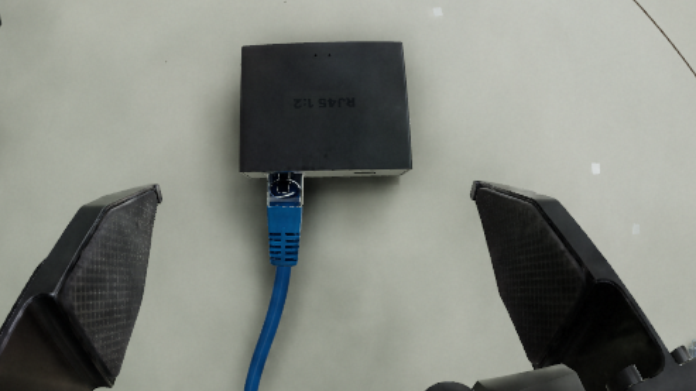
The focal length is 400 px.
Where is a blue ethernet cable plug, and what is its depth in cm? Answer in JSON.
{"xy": [280, 198], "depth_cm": 13.4}
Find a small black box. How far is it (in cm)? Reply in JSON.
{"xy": [328, 109], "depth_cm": 12.7}
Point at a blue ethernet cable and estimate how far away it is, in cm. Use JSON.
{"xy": [278, 281], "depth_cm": 13.4}
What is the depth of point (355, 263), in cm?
14.0
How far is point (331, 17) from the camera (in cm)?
15.1
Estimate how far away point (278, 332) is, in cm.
14.0
